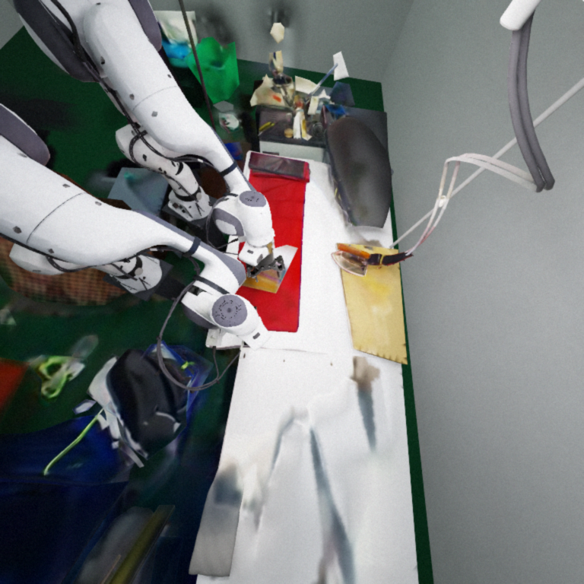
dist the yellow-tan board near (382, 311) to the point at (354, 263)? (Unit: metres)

approx. 0.268 m

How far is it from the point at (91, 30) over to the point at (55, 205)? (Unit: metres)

approx. 0.304 m

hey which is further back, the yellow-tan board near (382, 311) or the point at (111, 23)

the yellow-tan board near (382, 311)

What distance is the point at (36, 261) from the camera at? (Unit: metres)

approx. 0.458 m

